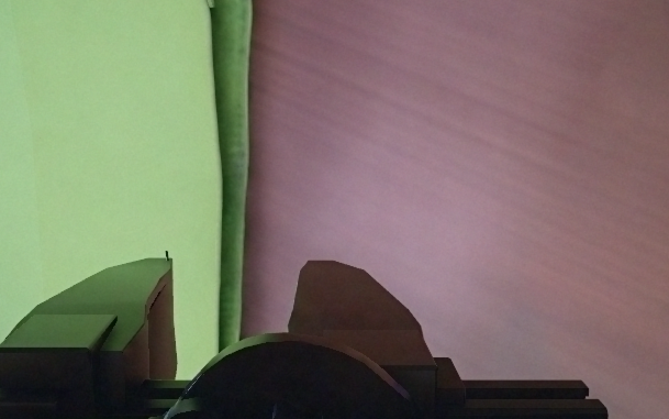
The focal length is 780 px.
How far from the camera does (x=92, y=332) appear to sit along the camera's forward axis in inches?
3.77

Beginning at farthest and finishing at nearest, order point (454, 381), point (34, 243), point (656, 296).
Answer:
point (34, 243)
point (656, 296)
point (454, 381)

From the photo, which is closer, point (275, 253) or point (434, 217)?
point (434, 217)

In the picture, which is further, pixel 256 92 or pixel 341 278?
pixel 256 92

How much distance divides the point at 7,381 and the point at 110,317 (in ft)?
0.051

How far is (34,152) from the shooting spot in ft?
0.805

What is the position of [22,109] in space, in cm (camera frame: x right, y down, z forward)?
(-9.8, -3.1, 24.1)

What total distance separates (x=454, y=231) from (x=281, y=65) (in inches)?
2.47

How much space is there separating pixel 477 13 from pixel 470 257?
6.1 centimetres

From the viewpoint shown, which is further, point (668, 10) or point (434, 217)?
point (434, 217)

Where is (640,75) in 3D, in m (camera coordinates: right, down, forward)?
(0.064, -0.028, 0.166)

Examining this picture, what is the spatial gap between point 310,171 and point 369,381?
0.434 ft

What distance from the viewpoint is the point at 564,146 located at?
17.9 cm

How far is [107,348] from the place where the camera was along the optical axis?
0.312 ft

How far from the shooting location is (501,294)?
0.199m

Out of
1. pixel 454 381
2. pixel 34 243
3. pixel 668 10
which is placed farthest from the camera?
pixel 34 243

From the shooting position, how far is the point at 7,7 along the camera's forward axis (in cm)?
22.6

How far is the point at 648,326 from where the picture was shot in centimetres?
18.4

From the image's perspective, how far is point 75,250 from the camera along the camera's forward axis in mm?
250

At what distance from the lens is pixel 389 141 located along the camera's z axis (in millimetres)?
199

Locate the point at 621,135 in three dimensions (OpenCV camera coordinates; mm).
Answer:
(62, -16, 172)

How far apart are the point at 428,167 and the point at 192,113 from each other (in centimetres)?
6.4

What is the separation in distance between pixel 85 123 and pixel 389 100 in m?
0.094
